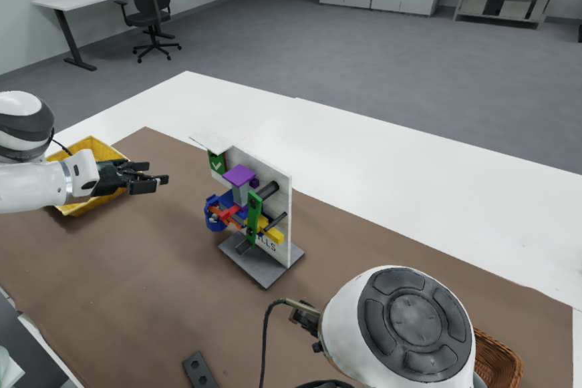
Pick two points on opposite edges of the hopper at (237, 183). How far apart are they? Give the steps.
Physical span ≈ 12.0 cm
Edge pixels: (235, 212), (239, 163)
Apparent span = √((239 − 235)² + (212 − 163)²) = 49 px
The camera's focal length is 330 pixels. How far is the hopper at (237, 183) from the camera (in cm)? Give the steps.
Distance = focal length × physical span / apparent span = 330 × 12.0 / 49 = 80.8 cm
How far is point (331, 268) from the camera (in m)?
0.922
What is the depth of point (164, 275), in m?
0.937
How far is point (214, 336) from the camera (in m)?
0.798
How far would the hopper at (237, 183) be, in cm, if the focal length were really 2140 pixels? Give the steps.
Distance = focal length × physical span / apparent span = 2140 × 12.0 / 49 = 524.1 cm
